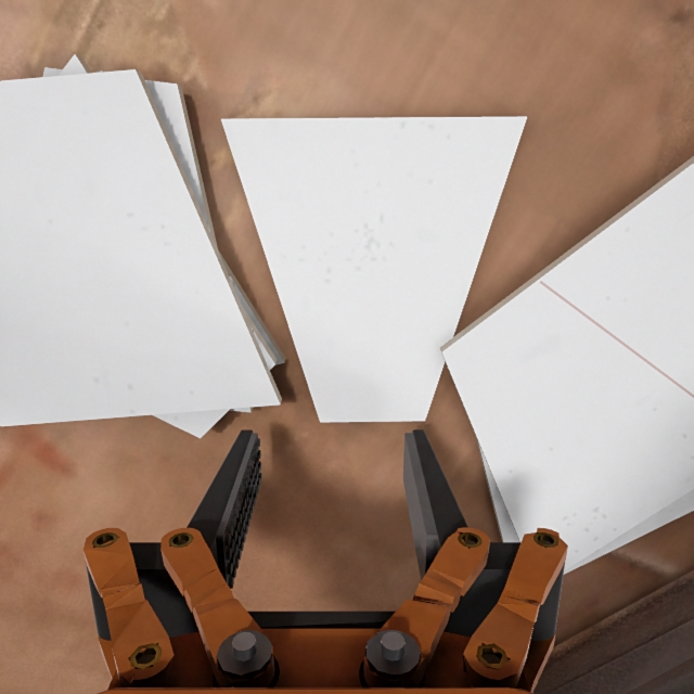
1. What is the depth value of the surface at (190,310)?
From where the picture was taken, the surface at (190,310) is about 207 millimeters away.
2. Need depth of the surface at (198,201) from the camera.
The depth of the surface at (198,201) is 207 millimeters.
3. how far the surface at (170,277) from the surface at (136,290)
Measured point to point, the surface at (170,277) and the surface at (136,290) are 14 millimeters apart.
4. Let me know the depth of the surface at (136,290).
The scene depth at the surface at (136,290) is 205 millimeters.
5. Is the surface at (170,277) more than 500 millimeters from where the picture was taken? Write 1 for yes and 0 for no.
0
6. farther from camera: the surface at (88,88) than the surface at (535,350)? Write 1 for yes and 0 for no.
0
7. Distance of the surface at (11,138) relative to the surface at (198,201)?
As the crow flies, the surface at (198,201) to the surface at (11,138) is 62 millimeters.
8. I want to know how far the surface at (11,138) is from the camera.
Relative to the camera, the surface at (11,138) sits at a depth of 189 millimeters.
